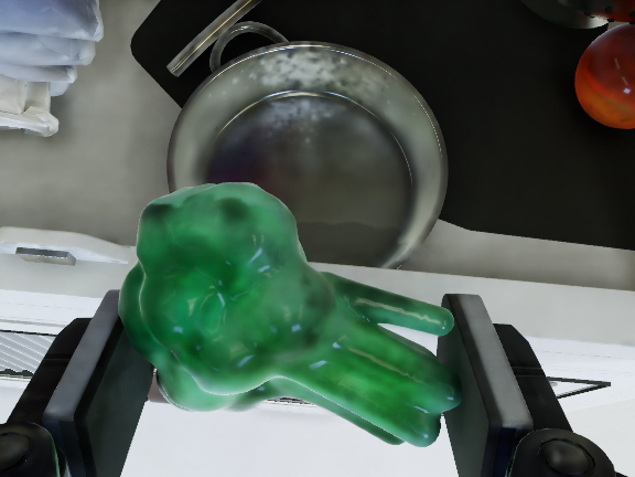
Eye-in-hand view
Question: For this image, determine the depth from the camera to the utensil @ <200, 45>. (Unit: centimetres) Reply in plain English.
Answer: Somewhere near 22.8cm.

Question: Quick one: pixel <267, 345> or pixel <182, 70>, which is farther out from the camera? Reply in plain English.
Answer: The more distant is pixel <182, 70>.

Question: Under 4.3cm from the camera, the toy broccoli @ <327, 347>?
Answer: No.

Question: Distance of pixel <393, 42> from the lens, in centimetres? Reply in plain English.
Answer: 26.2cm or so.

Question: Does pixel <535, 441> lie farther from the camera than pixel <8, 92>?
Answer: No.

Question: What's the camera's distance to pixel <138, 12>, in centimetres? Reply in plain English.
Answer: I'd say 26.1cm.

